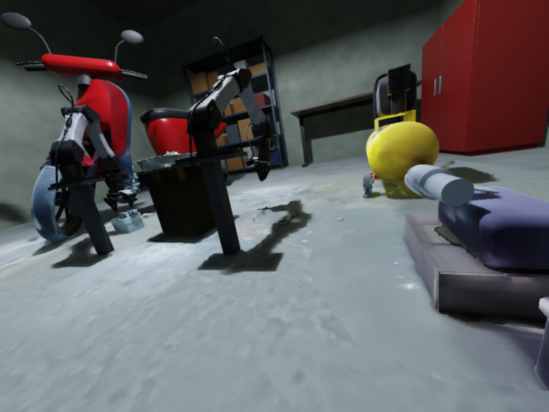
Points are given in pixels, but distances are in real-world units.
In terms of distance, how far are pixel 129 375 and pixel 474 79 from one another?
7.607ft

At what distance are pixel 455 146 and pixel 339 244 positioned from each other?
1.827 meters

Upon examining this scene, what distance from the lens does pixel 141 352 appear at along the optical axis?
0.346 m

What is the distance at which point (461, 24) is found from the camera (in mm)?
1482

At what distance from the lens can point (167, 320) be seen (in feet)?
1.344

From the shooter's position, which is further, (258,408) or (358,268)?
(358,268)

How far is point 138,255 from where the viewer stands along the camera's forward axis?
2.526 ft

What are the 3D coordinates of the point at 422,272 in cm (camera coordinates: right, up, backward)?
(29.2, -13.2, -39.4)

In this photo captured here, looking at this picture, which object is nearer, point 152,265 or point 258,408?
point 258,408

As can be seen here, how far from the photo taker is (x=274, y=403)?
244mm

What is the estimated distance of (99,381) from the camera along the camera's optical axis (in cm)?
30.9

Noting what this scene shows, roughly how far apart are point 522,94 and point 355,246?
1920 mm

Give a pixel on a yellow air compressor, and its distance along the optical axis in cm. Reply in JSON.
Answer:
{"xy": [412, 149], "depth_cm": 79.4}

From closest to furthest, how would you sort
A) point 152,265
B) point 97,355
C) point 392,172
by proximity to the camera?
point 97,355 < point 152,265 < point 392,172

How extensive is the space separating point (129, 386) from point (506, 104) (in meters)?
2.397

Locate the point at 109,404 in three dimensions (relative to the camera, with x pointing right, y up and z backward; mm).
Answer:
(-228, -273, -275)

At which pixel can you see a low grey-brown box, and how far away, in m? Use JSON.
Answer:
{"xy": [503, 275], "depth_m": 0.286}

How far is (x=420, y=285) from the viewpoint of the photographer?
38.8cm

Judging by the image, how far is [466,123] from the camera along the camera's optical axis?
4.987 feet
